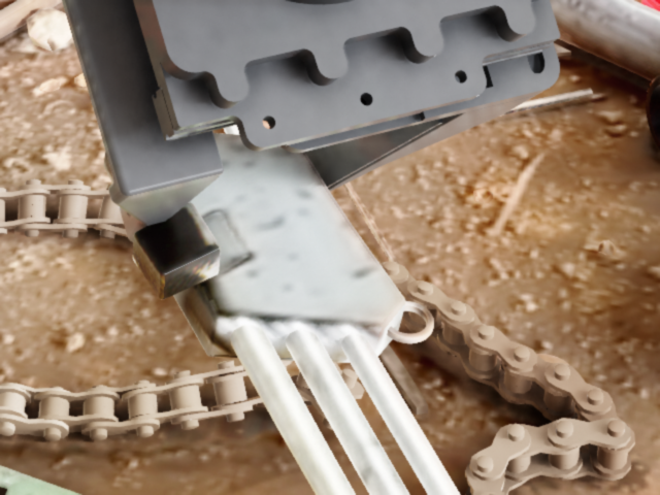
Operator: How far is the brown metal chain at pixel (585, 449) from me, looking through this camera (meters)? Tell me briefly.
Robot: Around 0.671 metres.
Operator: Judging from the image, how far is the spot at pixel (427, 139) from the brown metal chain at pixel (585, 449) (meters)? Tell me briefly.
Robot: Just about 0.197 metres.
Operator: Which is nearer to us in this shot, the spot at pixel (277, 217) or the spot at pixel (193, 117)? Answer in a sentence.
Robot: The spot at pixel (193, 117) is closer.
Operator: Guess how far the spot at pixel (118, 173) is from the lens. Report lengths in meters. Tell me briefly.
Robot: Somewhere near 0.448 metres.
